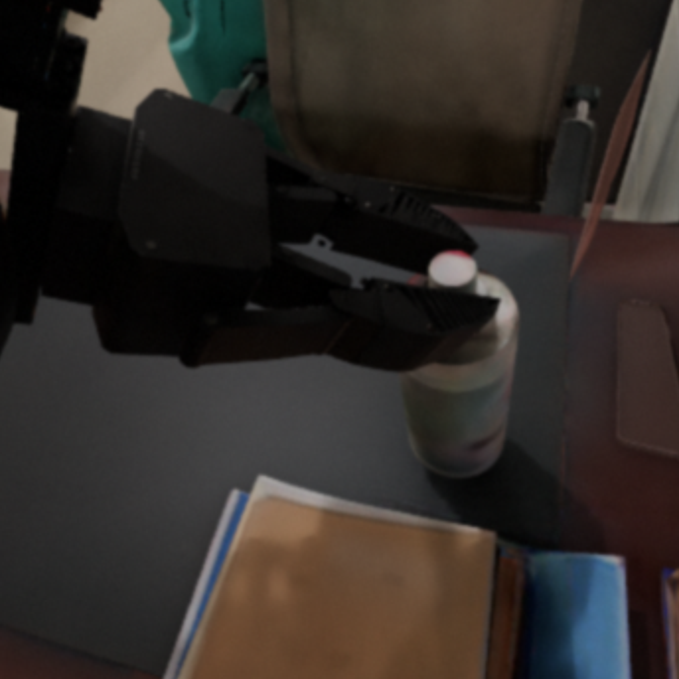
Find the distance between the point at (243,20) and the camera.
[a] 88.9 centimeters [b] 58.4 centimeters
a
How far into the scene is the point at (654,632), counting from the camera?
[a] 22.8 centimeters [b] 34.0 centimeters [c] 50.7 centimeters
b
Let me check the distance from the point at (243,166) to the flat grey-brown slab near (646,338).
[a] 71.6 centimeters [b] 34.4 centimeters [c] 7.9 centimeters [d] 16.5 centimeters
b
